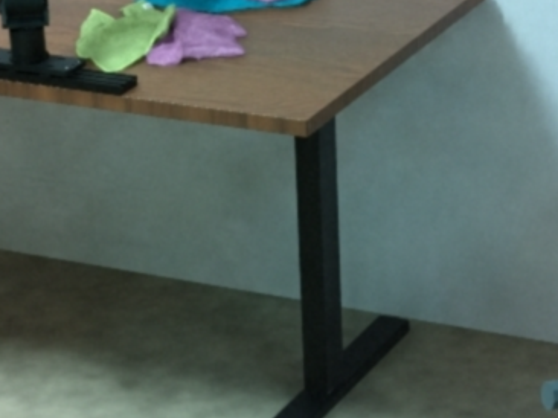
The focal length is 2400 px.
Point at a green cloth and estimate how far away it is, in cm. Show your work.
Pixel: (136, 34)
Edge pixels: (76, 46), (168, 26)
Apparent size = √((168 − 76)² + (46 − 26)²) = 94 px
True size ≈ 17.1 cm
Depth = focal length × true size / apparent size = 2400 × 17.1 / 94 = 436.6 cm
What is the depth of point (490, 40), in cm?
466.6
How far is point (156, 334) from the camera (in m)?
4.967
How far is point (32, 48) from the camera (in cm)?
418.3
